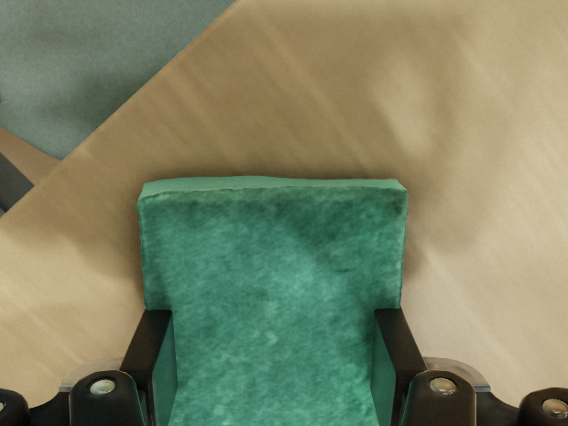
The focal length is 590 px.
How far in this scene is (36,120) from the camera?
466 millimetres

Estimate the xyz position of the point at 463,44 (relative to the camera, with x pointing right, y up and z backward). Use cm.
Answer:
(4.0, 3.8, -13.5)

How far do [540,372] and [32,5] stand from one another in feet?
1.36

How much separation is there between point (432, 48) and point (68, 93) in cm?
38.3

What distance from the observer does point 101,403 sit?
102 millimetres

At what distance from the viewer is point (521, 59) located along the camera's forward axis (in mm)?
136

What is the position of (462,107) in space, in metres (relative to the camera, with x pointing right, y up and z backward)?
(0.041, 0.024, -0.139)

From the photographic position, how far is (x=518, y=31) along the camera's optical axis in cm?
13.4

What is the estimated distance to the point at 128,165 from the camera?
5.65 inches

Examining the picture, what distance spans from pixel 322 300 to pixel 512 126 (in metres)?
0.06

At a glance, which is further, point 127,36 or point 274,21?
point 127,36

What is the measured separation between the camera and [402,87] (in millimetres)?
138

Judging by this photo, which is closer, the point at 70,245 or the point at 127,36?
the point at 70,245

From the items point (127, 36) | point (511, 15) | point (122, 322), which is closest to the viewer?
point (511, 15)

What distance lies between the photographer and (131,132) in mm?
141

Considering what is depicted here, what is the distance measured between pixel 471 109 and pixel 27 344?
130 millimetres

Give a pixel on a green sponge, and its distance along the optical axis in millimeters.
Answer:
[249,389], 147 millimeters

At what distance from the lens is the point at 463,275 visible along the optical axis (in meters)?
0.15
